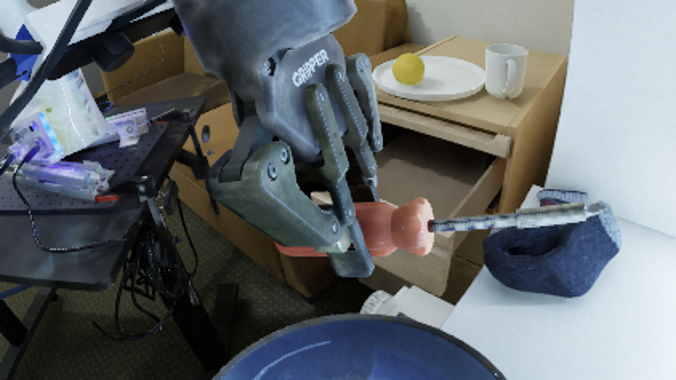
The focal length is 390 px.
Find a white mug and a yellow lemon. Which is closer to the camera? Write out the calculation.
White mug: pixel (503, 68), depth ≈ 69.4 cm
Yellow lemon: pixel (410, 68), depth ≈ 78.3 cm
Comparison: 69.4 < 78.3
Closer to the camera: white mug
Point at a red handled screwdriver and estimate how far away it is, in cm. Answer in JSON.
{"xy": [398, 231], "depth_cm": 18.8}
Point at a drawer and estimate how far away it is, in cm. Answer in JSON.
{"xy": [497, 141], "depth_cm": 64.2}
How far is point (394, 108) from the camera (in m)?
0.818
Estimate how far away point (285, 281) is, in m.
1.206
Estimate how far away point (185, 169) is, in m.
1.427
